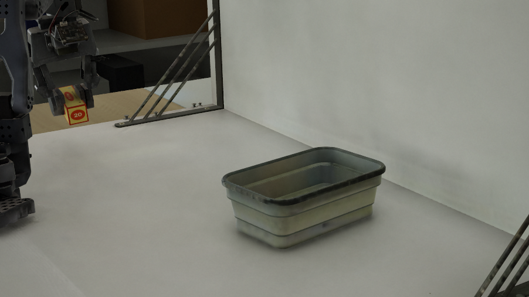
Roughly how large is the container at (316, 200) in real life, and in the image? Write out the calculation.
Real size ≈ 16.7 cm
Edge pixels: (235, 217), (381, 174)
Size in the image = √((381 - 235)² + (217 - 174)²) = 152 px
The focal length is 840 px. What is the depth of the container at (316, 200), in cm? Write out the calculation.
Distance = focal length · real size / size in the image = 840 · 16.7 / 152 = 92.3 cm
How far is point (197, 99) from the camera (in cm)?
153.4
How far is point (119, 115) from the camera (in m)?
1.439
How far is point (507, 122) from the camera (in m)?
0.884
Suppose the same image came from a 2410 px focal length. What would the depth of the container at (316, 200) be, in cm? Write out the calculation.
Distance = focal length · real size / size in the image = 2410 · 16.7 / 152 = 264.8 cm
